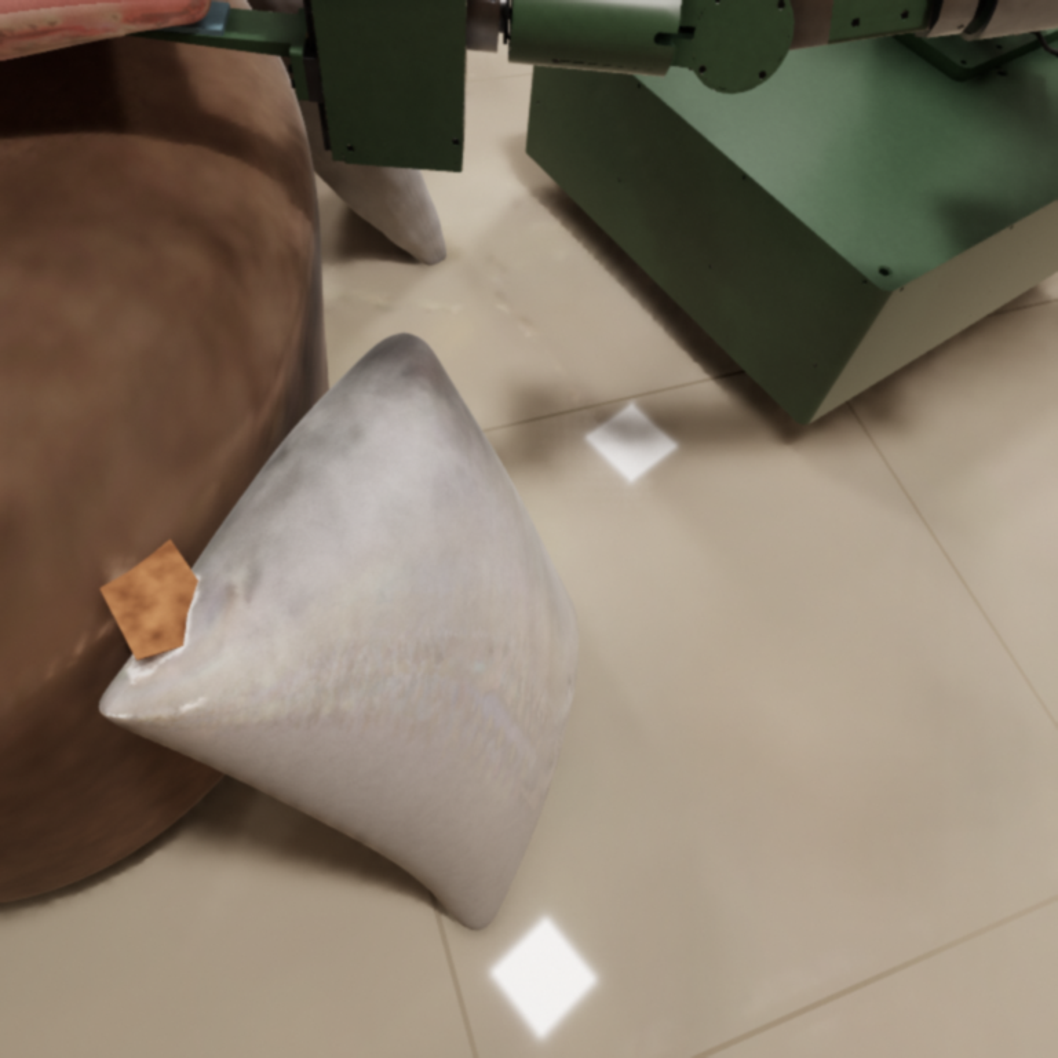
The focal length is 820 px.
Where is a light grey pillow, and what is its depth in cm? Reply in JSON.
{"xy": [389, 521], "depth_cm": 39.5}
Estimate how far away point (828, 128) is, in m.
0.80
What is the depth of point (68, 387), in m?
0.37
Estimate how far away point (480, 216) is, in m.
1.05
